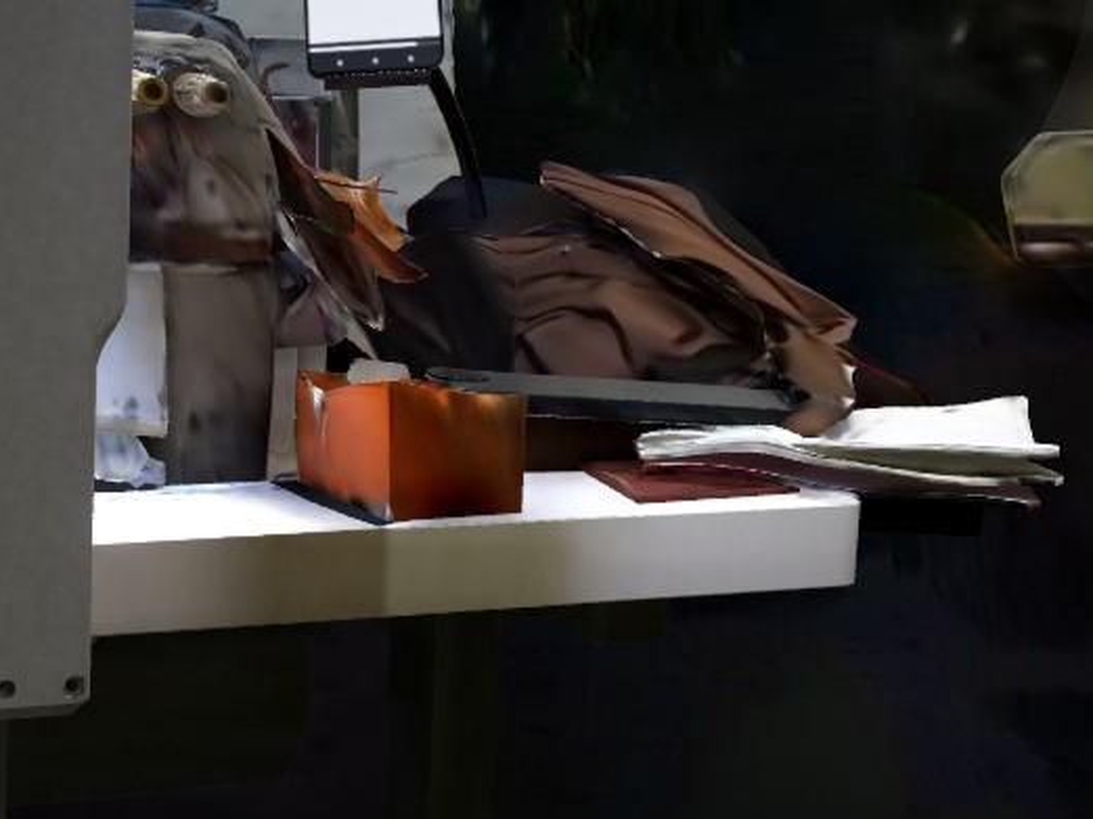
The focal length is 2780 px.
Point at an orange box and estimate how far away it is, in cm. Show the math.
Position in the image: (394, 426)
Edges: (406, 521), (412, 379)
Apparent size = √((412 - 406)² + (521 - 379)²) = 142 px
True size ≈ 5.9 cm
Distance from the camera = focal length × true size / apparent size = 2780 × 5.9 / 142 = 115.5 cm
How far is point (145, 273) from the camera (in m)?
1.202
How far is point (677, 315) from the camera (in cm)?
138.8
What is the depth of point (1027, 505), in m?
1.240
